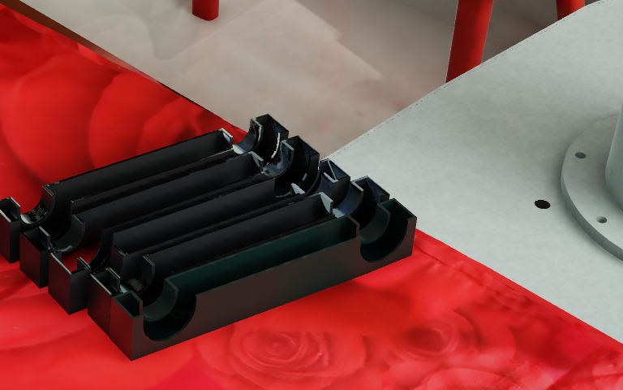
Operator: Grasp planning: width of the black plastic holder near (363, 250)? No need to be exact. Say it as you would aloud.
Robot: Four centimetres
